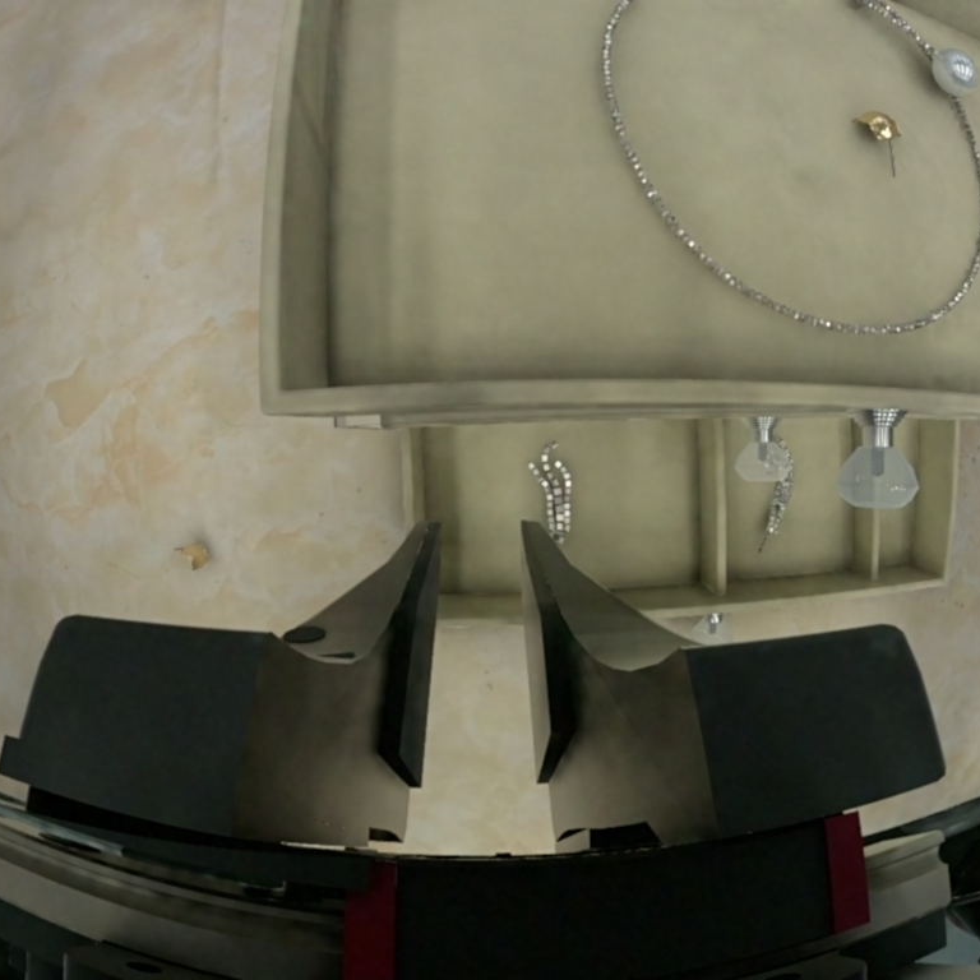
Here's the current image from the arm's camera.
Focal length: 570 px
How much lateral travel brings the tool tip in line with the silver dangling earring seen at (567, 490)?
3.3 centimetres right
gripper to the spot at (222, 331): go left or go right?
Left
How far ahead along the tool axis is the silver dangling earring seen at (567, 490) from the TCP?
4.2 centimetres
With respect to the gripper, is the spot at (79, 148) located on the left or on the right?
Left
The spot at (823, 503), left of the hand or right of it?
Right
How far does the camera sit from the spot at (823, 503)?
21.0 centimetres
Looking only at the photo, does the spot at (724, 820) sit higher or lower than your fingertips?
Lower
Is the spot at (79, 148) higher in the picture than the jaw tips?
Yes
